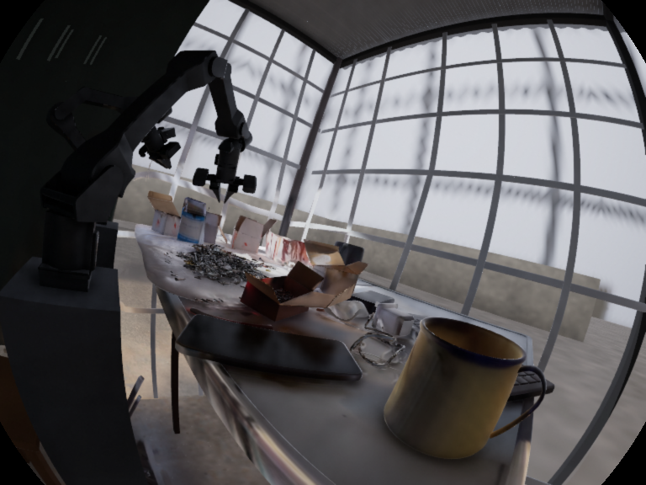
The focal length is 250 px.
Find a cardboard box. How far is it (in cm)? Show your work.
Location: (246, 239)
Edges: (249, 251), (256, 220)
Size in pixels = √((256 − 249)² + (251 − 220)²) = 32 px
Real size ≈ 10.1 cm
Depth = focal length × real size ÷ size in pixels = 250 × 10.1 ÷ 32 = 78.9 cm
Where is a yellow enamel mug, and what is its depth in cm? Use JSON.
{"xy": [458, 354], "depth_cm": 11.9}
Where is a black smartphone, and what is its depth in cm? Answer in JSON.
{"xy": [224, 340], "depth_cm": 19.8}
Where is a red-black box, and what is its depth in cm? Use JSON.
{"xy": [258, 299], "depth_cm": 30.4}
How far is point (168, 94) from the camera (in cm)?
26.7
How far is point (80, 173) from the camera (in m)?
0.17
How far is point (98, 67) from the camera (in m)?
0.55
